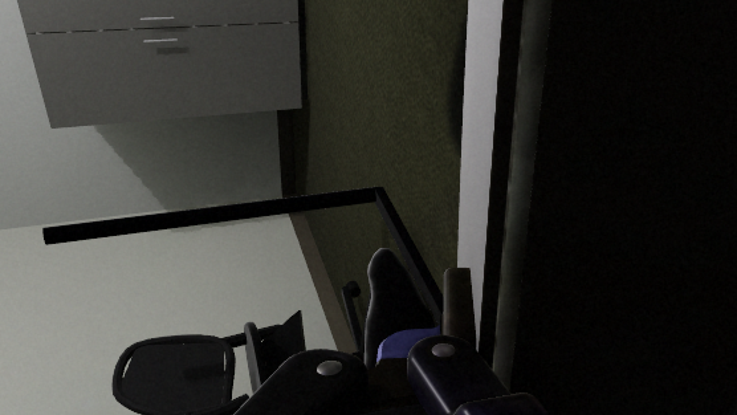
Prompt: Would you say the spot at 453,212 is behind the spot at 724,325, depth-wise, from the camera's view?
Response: Yes.

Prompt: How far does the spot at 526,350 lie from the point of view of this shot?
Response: ~12.2 centimetres.

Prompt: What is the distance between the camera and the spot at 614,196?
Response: ~10.7 centimetres.

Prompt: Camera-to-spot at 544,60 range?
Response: ~10.1 centimetres.

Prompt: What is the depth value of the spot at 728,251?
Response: ~11.0 centimetres.

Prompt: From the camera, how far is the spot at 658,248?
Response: ~11.0 centimetres.

